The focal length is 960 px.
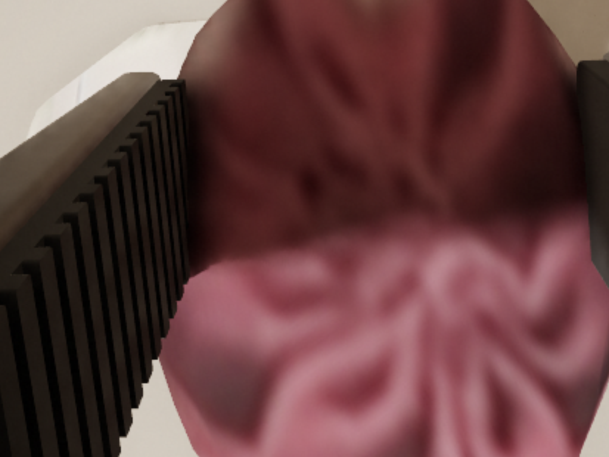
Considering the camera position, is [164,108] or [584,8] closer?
[164,108]

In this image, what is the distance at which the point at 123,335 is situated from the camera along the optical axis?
0.078m

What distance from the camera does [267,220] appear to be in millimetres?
104

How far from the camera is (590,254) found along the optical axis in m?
0.102

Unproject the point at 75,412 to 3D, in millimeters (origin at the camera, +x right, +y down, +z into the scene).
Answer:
(-15, 12, 64)

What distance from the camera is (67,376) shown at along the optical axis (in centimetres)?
6.2

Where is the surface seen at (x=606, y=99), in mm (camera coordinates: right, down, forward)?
(29, -13, 92)

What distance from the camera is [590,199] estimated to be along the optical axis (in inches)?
3.99

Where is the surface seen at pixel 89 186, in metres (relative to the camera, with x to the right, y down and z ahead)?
(-0.016, -0.003, 0.071)

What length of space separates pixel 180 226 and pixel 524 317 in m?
0.038

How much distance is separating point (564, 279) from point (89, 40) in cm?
11.5

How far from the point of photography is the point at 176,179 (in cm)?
10.0

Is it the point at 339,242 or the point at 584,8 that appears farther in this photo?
the point at 584,8

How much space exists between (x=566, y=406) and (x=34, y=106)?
0.122 metres

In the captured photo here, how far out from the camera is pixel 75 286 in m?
0.064

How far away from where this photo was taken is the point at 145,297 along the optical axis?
8.6cm

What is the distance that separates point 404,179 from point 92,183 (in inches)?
1.58

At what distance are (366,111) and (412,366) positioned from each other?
28 millimetres

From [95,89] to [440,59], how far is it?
0.308 feet

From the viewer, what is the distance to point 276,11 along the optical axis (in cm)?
10.6

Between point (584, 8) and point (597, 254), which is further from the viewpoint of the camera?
point (584, 8)
